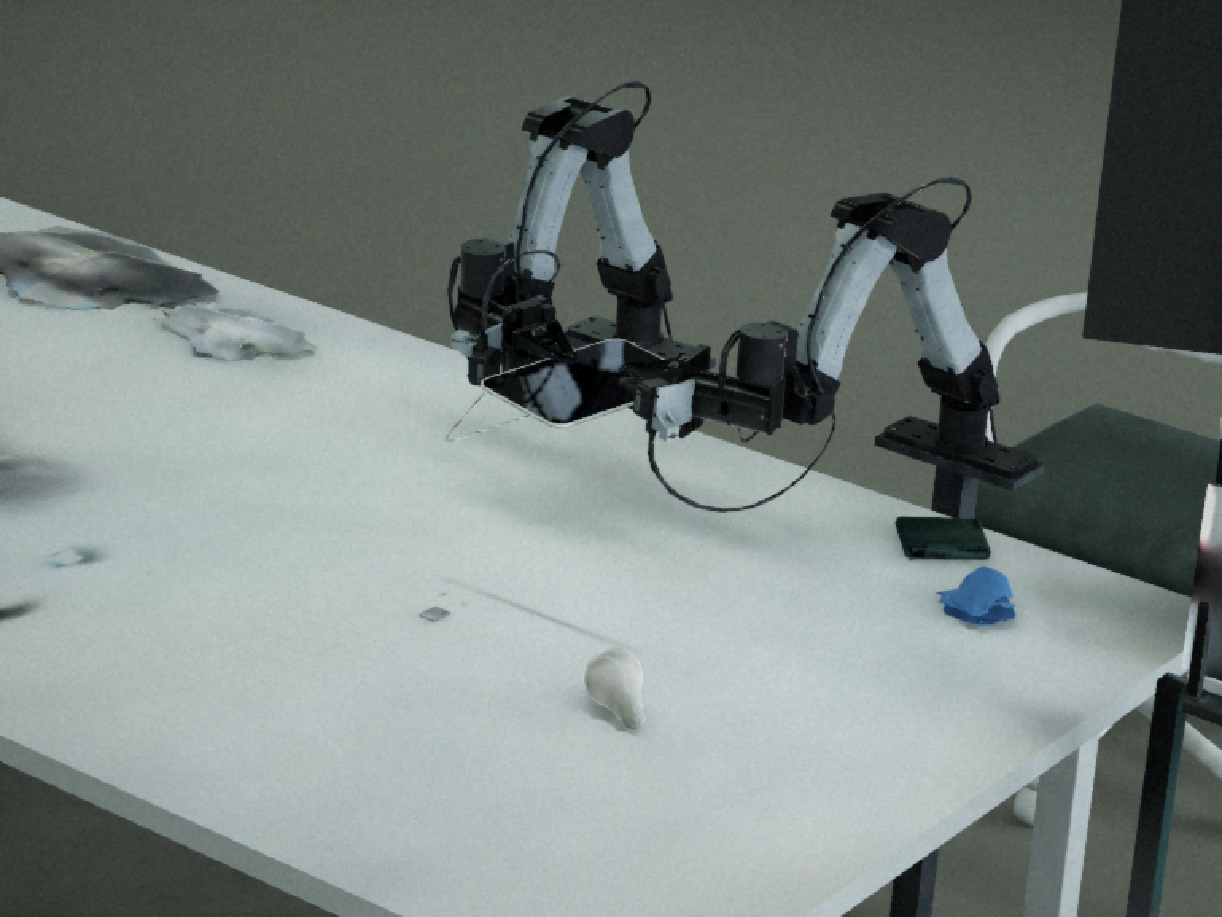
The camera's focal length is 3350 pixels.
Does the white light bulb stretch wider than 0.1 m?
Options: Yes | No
No

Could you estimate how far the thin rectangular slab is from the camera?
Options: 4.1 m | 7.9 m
4.1 m

